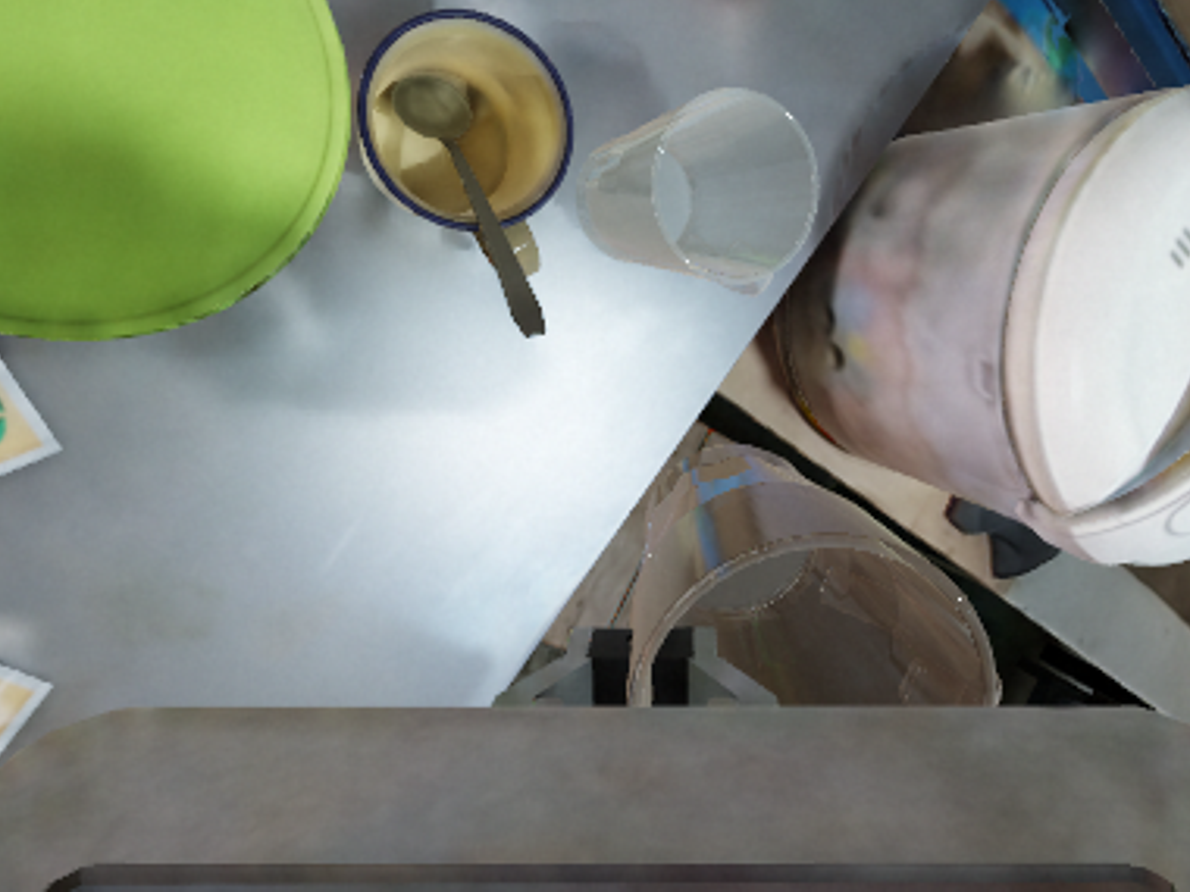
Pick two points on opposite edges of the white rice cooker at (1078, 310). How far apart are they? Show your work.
True size ≈ 23.0 cm
Edge pixels: (988, 510), (1180, 87)
Apparent size = √((1180 − 988)² + (510 − 87)²) = 465 px
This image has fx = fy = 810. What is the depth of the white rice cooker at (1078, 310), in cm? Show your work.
Depth = focal length × true size ÷ apparent size = 810 × 23.0 ÷ 465 = 40.1 cm
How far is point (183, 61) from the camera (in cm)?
22.2
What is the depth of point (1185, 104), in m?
0.381
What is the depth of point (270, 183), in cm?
23.6
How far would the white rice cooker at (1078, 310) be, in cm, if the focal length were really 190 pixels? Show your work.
Depth = focal length × true size ÷ apparent size = 190 × 23.0 ÷ 465 = 9.4 cm
